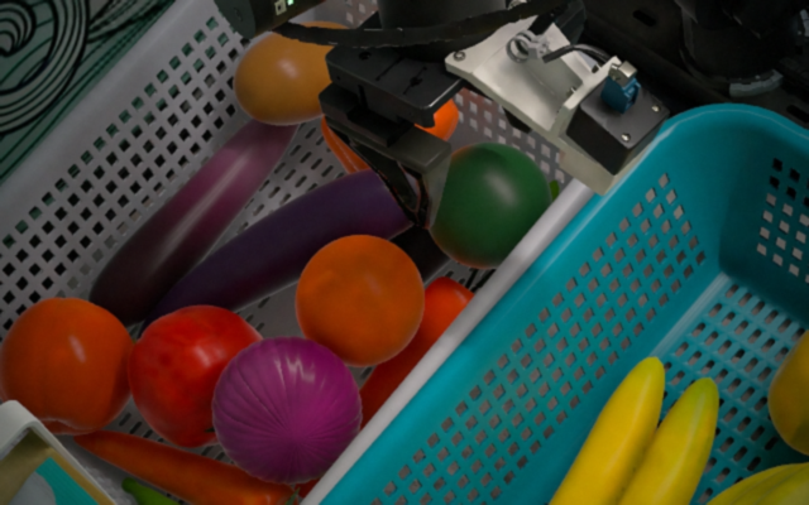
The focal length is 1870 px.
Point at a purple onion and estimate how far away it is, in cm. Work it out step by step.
Position in the image: (269, 397)
Opposite edges: (237, 465), (332, 351)
Apparent size = √((332 − 237)² + (465 − 351)²) = 148 px
Actual size ≈ 7.6 cm
Distance = focal length × actual size / apparent size = 1870 × 7.6 / 148 = 96.0 cm
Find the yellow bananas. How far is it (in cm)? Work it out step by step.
Position in the image: (601, 469)
Opposite edges: (595, 422), (699, 480)
Apparent size = √((699 − 595)² + (480 − 422)²) = 119 px
Actual size ≈ 6.0 cm
Distance = focal length × actual size / apparent size = 1870 × 6.0 / 119 = 94.3 cm
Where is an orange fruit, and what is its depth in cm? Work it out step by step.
Position in the image: (362, 299)
Opposite edges: (308, 262), (413, 335)
Apparent size = √((413 − 308)² + (335 − 262)²) = 128 px
Actual size ≈ 6.7 cm
Distance = focal length × actual size / apparent size = 1870 × 6.7 / 128 = 97.9 cm
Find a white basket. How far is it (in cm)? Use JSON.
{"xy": [142, 71], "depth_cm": 103.4}
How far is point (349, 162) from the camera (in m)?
1.04
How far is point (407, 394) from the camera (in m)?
0.90
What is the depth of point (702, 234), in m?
0.99
